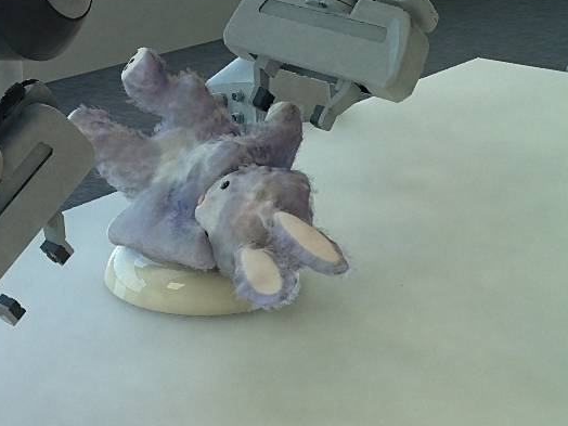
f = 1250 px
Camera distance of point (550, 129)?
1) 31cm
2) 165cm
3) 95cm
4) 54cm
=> 2
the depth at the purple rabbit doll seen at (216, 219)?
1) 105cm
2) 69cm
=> 1
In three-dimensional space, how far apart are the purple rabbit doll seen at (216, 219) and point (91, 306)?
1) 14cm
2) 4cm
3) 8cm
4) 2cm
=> 1
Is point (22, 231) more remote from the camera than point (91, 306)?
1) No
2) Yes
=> 1
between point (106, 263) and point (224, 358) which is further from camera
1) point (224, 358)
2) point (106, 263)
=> 2
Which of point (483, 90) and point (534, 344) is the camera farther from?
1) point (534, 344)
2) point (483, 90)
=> 2
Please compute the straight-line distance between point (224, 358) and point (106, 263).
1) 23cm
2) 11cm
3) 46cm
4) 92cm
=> 1
